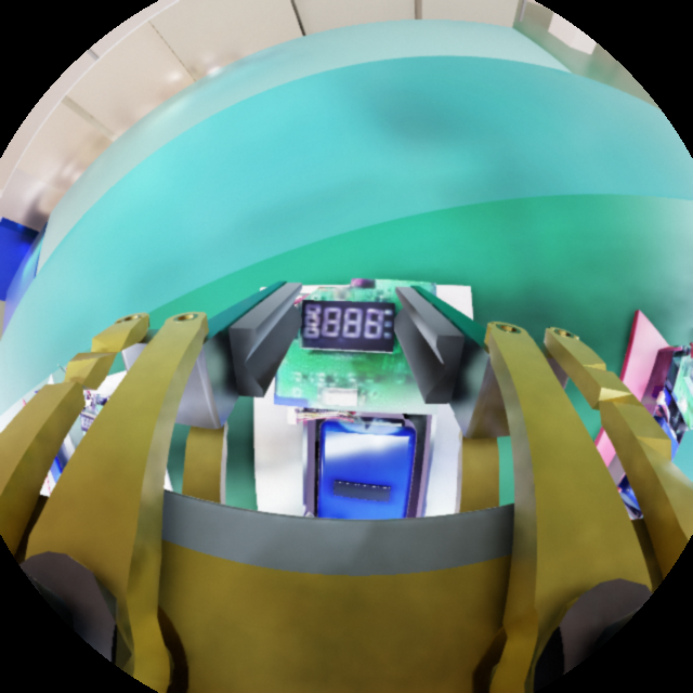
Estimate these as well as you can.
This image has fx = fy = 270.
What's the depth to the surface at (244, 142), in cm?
27.8 cm
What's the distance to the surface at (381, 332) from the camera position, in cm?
12.7 cm
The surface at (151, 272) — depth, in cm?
28.2 cm
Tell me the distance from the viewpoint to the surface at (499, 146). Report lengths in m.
0.225 m
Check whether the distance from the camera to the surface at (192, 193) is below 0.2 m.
No
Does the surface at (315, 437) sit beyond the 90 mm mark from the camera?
Yes
